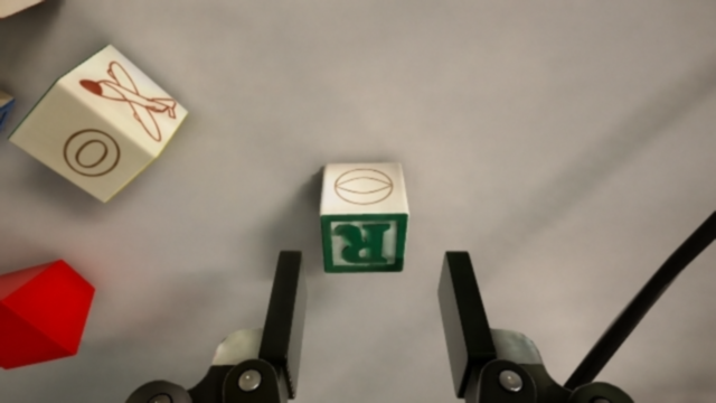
[request] How far is the spot at column 153, row 348 from where the picture was taken, in millimetres? Reply in plain English.
[reply] The spot at column 153, row 348 sits about 240 millimeters away.
[request] Tell me the depth offset from the spot at column 133, row 129 to the spot at column 694, row 128. Give it in millimetres. Reply in plain English.
[reply] Around 34 millimeters, I think.
[request] the spot at column 120, row 306 vs the spot at column 503, row 133, which is further away
Reply in plain English.
[reply] The spot at column 120, row 306 is more distant.
[request] What's the distance between the cube seen at column 364, row 208 and the spot at column 60, row 367, in millimetres? Reply in plain English.
[reply] My estimate is 238 millimeters.
[request] Which one's nearer, the cube seen at column 364, row 208 or the spot at column 38, row 356? Reply in plain English.
[reply] The cube seen at column 364, row 208, I think.
[request] Need depth of the spot at column 60, row 367 from the camera. Give it in millimetres. Reply in plain English.
[reply] Maybe 252 millimeters.
